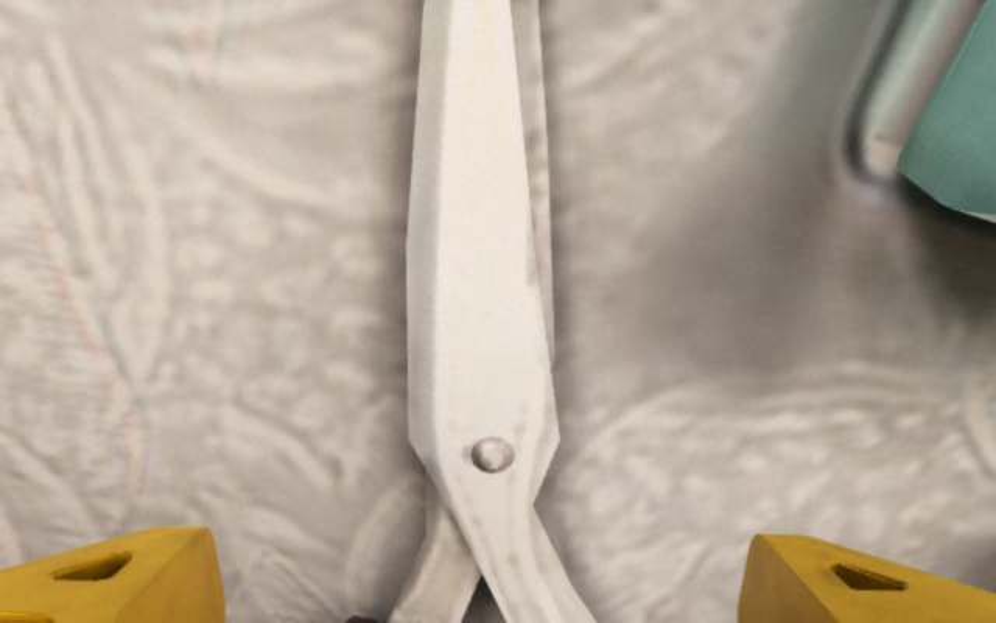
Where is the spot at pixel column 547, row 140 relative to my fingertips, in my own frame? right: 7 mm, up: 38 mm, forward: 26 mm
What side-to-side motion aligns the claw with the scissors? right: 1 mm
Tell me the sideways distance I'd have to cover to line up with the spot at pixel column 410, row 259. left: 8 mm
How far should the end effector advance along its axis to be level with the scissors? approx. 23 mm
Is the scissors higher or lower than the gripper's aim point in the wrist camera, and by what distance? up: 24 mm
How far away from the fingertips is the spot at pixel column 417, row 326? approx. 29 mm
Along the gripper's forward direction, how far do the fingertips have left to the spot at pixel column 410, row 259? approx. 23 mm
